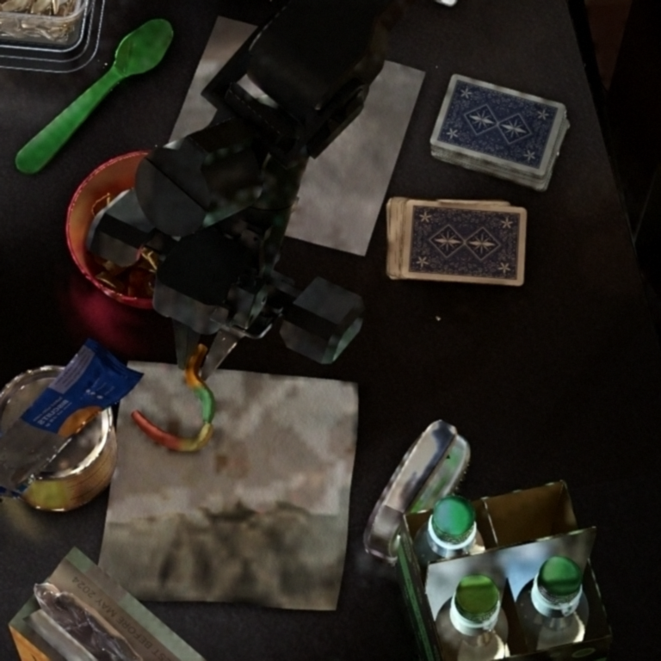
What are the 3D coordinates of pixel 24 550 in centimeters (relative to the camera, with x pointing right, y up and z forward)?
(-21.2, -15.2, 173.2)

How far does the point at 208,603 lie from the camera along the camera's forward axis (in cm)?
171.8

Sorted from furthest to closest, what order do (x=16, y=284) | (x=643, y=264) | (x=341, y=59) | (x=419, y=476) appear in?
1. (x=643, y=264)
2. (x=16, y=284)
3. (x=419, y=476)
4. (x=341, y=59)

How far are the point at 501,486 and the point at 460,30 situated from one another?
0.370 meters

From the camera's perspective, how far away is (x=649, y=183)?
2386 mm

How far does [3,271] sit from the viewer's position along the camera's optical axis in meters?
1.818

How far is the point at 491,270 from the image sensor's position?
5.960 ft

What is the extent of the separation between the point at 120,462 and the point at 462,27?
43.4cm

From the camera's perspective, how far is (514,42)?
1.902 metres

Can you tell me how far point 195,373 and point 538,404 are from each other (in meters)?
0.249

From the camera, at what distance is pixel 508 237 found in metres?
1.827

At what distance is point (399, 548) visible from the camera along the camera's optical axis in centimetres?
167.7

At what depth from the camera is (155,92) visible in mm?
1880

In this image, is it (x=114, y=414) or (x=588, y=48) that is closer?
(x=114, y=414)

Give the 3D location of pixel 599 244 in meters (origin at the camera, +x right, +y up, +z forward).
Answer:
(0.197, 0.063, 1.834)

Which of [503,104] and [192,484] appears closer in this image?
[192,484]

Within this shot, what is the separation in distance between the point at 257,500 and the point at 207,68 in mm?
347
